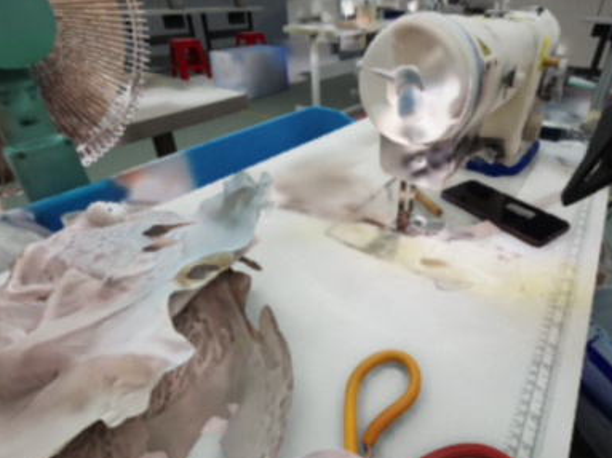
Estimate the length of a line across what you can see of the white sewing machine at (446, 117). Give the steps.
Actual span: about 27.2 cm
Edges: (401, 264), (479, 14)
Span in the image = sqrt((479 - 401)^2 + (264 - 14)^2) = 262 px
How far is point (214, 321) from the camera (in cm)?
30.4
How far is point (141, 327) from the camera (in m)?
0.24
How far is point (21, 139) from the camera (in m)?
0.52
